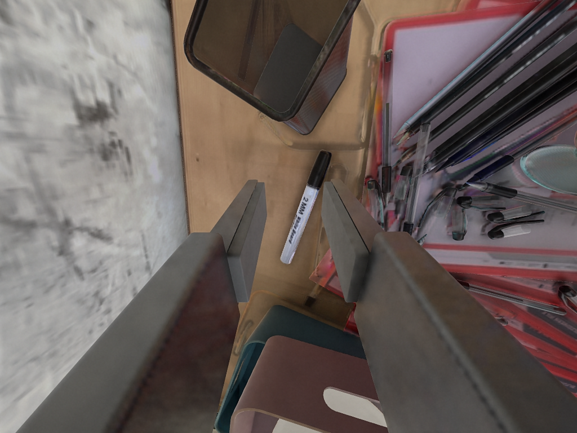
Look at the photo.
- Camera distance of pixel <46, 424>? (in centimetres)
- ~1.6 centimetres
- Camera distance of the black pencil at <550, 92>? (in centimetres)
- ~14.4 centimetres
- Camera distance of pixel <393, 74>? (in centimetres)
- ~16.6 centimetres
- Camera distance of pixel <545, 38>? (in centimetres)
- ~14.5 centimetres
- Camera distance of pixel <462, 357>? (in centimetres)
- ~2.0 centimetres
